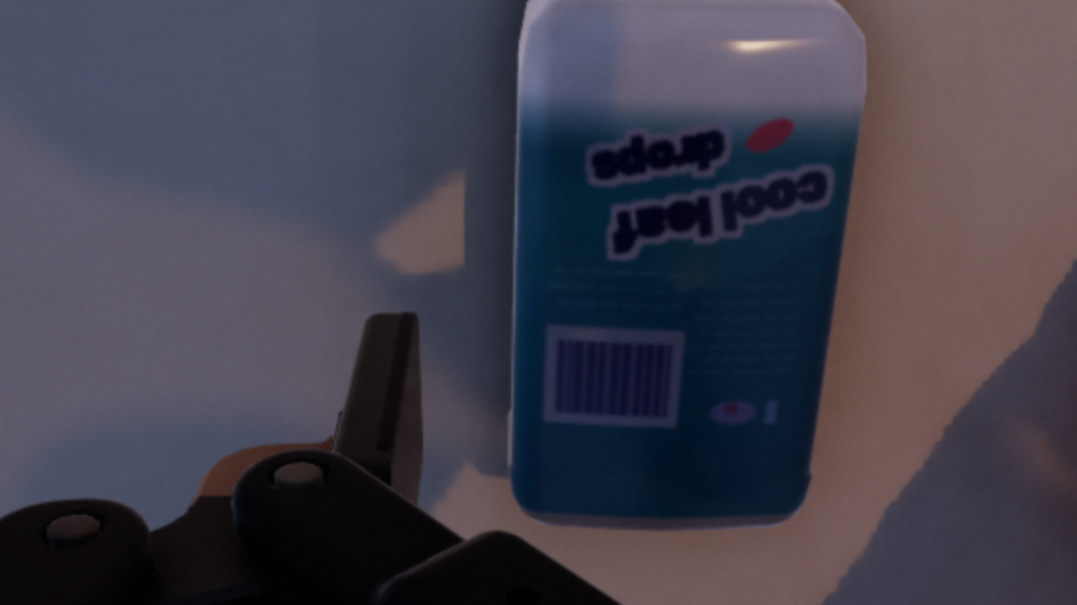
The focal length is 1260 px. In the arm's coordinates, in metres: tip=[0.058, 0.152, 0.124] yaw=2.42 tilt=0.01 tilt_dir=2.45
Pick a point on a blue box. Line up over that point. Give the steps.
Blue box: at (619, 365)
Spot straight below the gripper: (696, 209)
Gap right in the image ≈ -0.012 m
Gap up in the image ≈ -0.030 m
Image right, in the arm's axes = (cos(yaw), sin(yaw)) = (cos(2.42), sin(2.42)) = (-0.751, 0.661)
Image up, in the arm's axes = (-sin(yaw), cos(yaw)) = (-0.661, -0.751)
Move = gap right * image right + gap up * image up = -0.012 * (-0.751, 0.661) + (-0.030) * (-0.661, -0.751) = (0.029, 0.015) m
New position = tip + move = (0.058, 0.152) + (0.029, 0.015) = (0.087, 0.167) m
Distance to move = sqrt(0.029^2 + 0.015^2) = 0.033 m
Lined up to begin with (within 0.02 m)? 0.033 >= 0.02, so no
